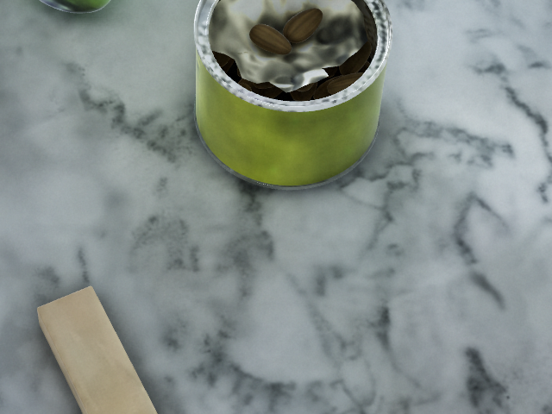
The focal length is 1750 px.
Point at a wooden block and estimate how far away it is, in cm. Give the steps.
Position in the image: (72, 318)
Edges: (64, 377), (123, 347)
Size in the image = sqrt((123 - 64)^2 + (377 - 347)^2) = 66 px
Physical size: about 2.7 cm
Distance = focal length * physical size / size in the image = 1750 * 2.7 / 66 = 71.6 cm
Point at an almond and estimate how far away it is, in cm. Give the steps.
Position in the image: (307, 26)
Edges: (294, 15), (313, 34)
Size in the image = sqrt((313 - 294)^2 + (34 - 15)^2) = 27 px
Physical size: about 1.2 cm
Distance = focal length * physical size / size in the image = 1750 * 1.2 / 27 = 77.8 cm
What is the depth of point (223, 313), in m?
0.734
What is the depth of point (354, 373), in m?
0.722
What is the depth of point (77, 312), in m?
0.714
